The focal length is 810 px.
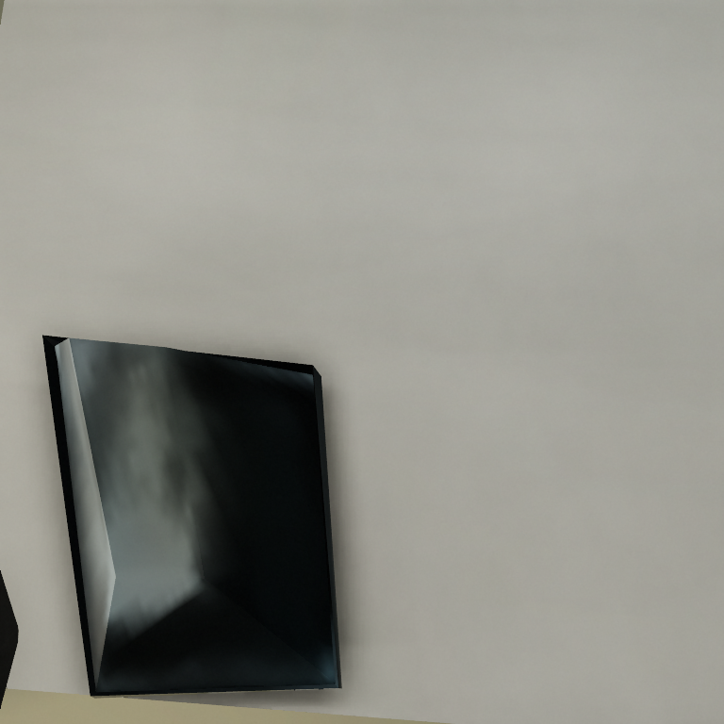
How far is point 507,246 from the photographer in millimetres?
173

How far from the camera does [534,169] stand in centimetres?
17.6

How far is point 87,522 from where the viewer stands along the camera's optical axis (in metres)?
0.148

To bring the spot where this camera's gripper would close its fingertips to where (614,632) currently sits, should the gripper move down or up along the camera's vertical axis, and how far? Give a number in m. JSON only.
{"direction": "down", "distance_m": 0.021}

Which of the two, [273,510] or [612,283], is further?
[612,283]

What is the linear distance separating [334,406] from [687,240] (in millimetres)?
84

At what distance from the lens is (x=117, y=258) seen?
17.5 centimetres

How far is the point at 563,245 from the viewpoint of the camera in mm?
173

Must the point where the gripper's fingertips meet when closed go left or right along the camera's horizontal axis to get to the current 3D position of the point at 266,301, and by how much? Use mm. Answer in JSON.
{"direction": "left", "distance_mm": 22}

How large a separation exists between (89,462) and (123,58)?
96mm

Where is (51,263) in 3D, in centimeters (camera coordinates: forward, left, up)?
(17.5, 6.7, 2.1)

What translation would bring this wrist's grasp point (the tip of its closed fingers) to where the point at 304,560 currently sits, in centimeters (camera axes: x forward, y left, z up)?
(4.2, 1.2, -0.6)

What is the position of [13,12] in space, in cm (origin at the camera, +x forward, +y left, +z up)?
(18.6, 8.0, 8.1)

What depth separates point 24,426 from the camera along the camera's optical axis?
0.169 meters

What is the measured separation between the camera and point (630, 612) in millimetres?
159

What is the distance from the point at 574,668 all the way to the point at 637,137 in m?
0.113

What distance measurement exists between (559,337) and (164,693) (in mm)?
105

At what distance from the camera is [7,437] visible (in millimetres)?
168

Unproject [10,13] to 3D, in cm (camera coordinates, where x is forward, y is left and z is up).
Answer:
(18.6, 8.1, 8.0)

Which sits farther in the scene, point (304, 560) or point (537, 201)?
point (537, 201)

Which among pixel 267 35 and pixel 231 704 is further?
pixel 267 35

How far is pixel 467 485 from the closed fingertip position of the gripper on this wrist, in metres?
0.058

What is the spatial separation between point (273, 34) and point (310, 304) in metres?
0.064

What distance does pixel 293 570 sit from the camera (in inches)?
5.94

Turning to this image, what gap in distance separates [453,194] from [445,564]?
0.078 meters
